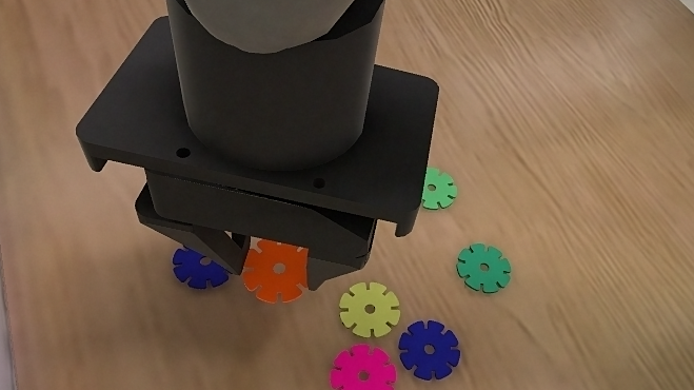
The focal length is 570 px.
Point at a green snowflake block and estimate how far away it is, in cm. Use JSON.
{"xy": [489, 286], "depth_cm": 33.0}
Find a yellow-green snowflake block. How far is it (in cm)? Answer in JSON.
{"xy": [362, 299], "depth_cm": 30.9}
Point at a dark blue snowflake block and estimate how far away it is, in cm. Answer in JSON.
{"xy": [428, 364], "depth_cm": 29.6}
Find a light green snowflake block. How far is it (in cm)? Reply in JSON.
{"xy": [434, 181], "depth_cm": 36.7}
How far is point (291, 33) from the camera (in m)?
0.129
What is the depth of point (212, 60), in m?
0.141
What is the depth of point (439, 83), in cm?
42.5
